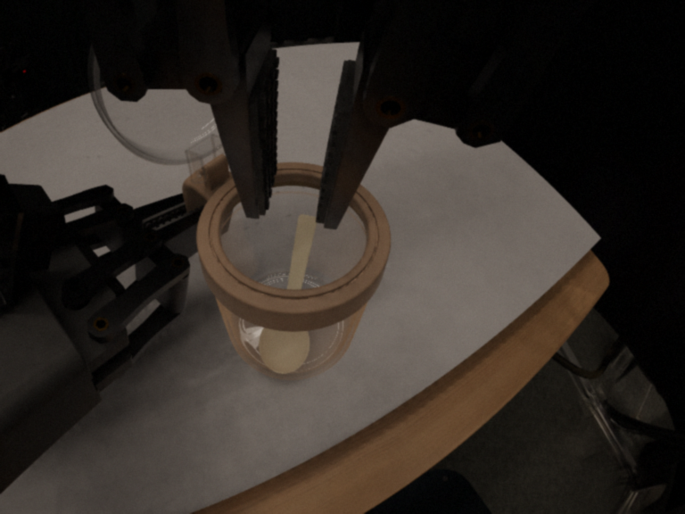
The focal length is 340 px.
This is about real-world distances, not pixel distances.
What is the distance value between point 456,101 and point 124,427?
0.716 feet

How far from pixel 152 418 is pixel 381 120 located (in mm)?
193

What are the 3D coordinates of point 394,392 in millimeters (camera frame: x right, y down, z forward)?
(32, 82, 192)

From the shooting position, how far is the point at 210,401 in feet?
0.562

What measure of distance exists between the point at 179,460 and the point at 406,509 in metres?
0.503

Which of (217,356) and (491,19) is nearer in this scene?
(491,19)

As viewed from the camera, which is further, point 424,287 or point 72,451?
point 424,287

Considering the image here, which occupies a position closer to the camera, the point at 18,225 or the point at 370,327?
the point at 18,225

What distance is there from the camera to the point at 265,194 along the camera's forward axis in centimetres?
10.6

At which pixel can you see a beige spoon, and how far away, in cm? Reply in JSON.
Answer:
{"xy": [303, 231], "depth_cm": 18.1}

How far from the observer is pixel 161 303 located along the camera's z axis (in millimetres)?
142

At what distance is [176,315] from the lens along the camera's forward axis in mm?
143

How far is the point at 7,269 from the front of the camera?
70 mm

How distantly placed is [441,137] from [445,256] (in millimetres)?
178

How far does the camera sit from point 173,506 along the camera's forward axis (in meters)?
0.131

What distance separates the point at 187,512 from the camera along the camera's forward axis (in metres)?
0.131

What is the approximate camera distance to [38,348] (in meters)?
0.073

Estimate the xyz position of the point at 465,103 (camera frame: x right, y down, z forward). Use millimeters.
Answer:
(25, -31, 60)
